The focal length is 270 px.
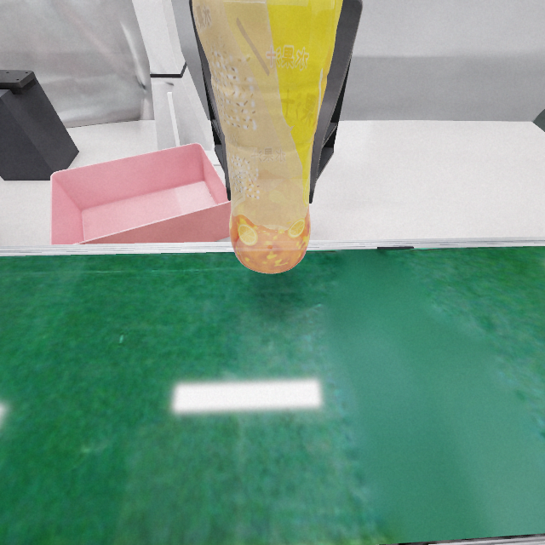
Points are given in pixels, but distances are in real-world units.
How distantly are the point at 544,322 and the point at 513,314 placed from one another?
0.03m

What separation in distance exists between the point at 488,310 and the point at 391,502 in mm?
209

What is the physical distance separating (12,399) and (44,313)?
7.9 cm

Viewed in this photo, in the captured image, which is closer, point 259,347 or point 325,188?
point 259,347

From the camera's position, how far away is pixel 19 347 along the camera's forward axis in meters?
0.25

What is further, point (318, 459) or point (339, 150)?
point (339, 150)

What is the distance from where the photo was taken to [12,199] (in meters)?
0.67

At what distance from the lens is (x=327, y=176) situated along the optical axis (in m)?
0.75

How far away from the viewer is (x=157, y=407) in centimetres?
22.0

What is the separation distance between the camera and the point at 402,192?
2.355ft

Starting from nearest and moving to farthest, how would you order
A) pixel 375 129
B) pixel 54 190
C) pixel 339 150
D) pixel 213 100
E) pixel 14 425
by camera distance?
pixel 213 100, pixel 14 425, pixel 54 190, pixel 339 150, pixel 375 129

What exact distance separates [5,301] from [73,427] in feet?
0.53

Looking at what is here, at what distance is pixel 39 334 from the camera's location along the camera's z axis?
0.835 ft

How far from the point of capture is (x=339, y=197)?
2.301 ft

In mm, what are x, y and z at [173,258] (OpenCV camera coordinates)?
(-115, -16, 312)

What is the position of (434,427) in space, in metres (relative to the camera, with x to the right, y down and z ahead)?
(0.130, 0.124, 0.216)

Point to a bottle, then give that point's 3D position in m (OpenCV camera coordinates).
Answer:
(266, 143), at (-0.003, -0.069, 0.144)

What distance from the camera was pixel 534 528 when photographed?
0.18 metres
